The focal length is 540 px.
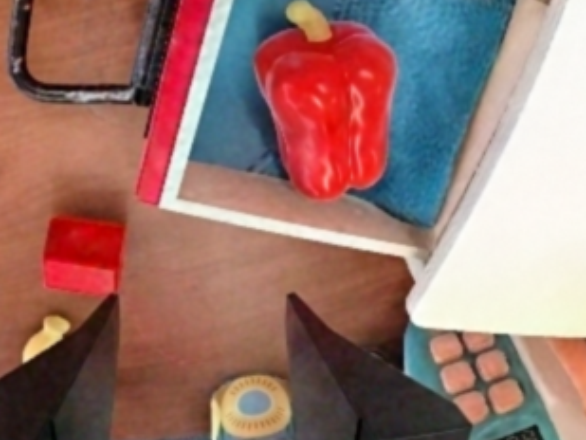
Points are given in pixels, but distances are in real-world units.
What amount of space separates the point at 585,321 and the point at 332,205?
14.0 cm

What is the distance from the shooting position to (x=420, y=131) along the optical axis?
0.680ft

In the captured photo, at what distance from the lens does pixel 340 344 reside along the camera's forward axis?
133 mm

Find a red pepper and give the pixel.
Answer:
(342, 97)

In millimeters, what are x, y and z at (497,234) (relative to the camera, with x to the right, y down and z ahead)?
(74, 7, 185)

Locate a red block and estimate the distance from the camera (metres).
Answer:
[76, 260], 0.246 metres

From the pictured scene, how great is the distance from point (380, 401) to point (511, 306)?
0.127 meters

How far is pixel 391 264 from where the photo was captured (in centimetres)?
32.5

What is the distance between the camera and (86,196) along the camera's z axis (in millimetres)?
266

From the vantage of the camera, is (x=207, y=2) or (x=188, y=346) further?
(x=188, y=346)

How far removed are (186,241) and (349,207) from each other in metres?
0.115

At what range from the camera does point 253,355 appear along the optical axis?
0.359m

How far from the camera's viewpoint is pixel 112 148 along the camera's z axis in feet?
0.828

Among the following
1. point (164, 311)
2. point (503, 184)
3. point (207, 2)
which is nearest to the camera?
point (207, 2)

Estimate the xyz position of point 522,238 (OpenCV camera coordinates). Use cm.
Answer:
(8.6, 0.9, 18.9)

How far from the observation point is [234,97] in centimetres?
19.8

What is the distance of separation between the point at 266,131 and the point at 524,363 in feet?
0.671

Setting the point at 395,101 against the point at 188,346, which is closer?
the point at 395,101

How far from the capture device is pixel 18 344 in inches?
12.99
